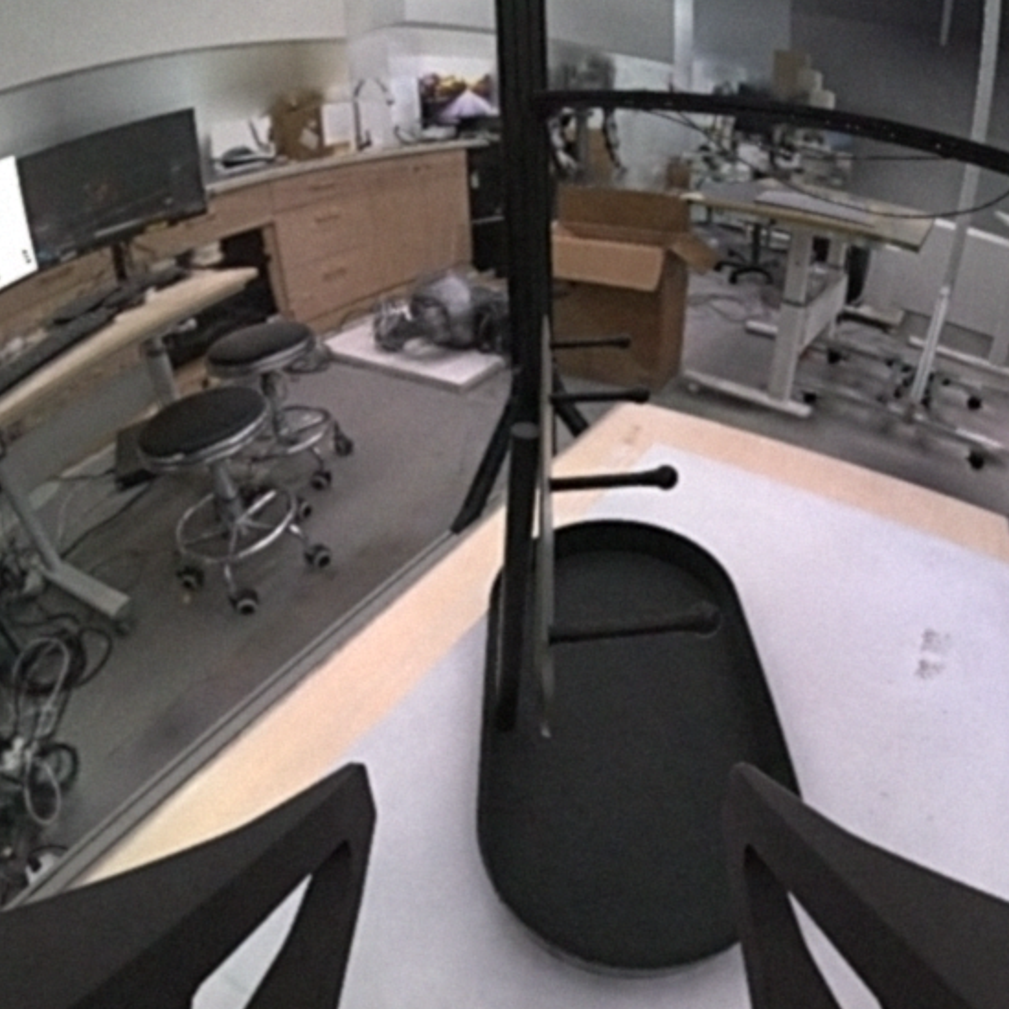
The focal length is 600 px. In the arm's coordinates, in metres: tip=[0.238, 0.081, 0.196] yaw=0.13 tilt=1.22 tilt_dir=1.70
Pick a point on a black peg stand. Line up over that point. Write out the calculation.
Black peg stand: at (642, 612)
Where the gripper would land: (554, 970)
Offset right in the image: about 0.054 m
Offset up in the image: about 0.224 m
Image right, in the arm's axes = (cos(yaw), sin(yaw)) = (cos(0.13), sin(0.13)) = (0.992, 0.130)
Image up, in the arm's axes = (-sin(yaw), cos(yaw)) = (-0.130, 0.992)
Move = offset right * image right + offset up * image up = 0.054 * (0.992, 0.130) + 0.224 * (-0.130, 0.992) = (0.024, 0.229) m
New position = tip + move = (0.238, 0.081) + (0.024, 0.229) = (0.262, 0.310) m
Distance to move = sqrt(0.024^2 + 0.229^2) = 0.230 m
Lined up before moving (within 0.02 m)? 0.230 >= 0.02, so no
